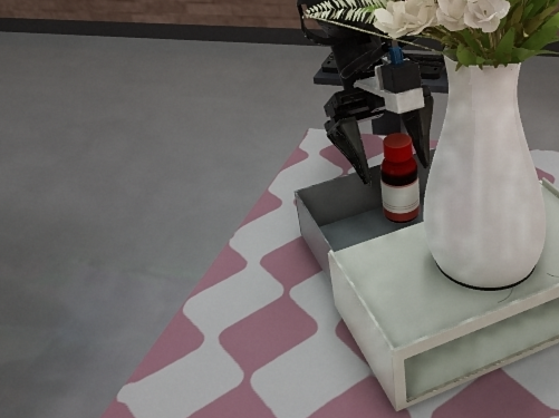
> The small red bottle located at column 396, row 178: how wide?
Around 42 mm, I'd say.
> Given the white vase and the small red bottle located at column 396, row 178, return the one farther from the camera.
Probably the small red bottle.
